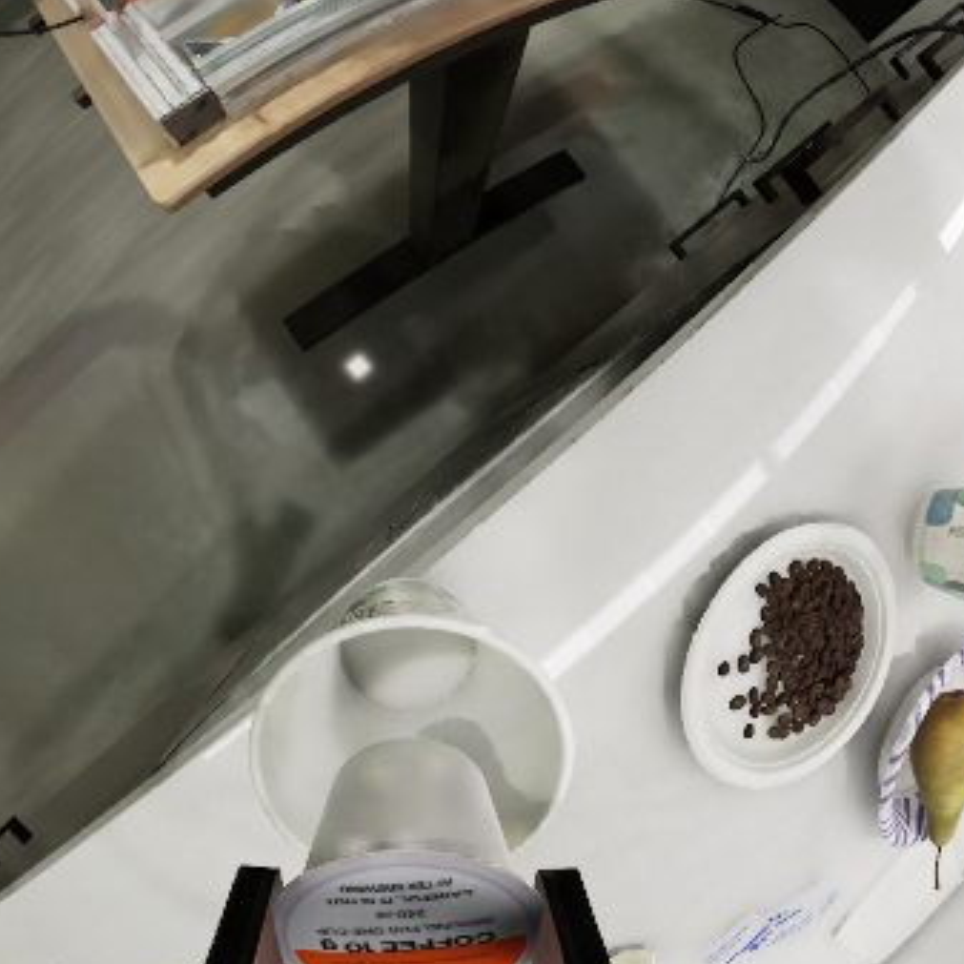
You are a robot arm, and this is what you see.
### On which side, left or right, of the fingers is the green pear @ <945, 762>?
a) right b) left
a

### Say which of the wipe packet @ <739, 948> and the white plate @ <713, 750> is closer to the gripper's fingertips.
a) the wipe packet b) the white plate
b

### How far is the green pear @ <945, 762> beyond where the jaws currently end, along the gripper axis?
a) 115 mm b) 73 mm
a

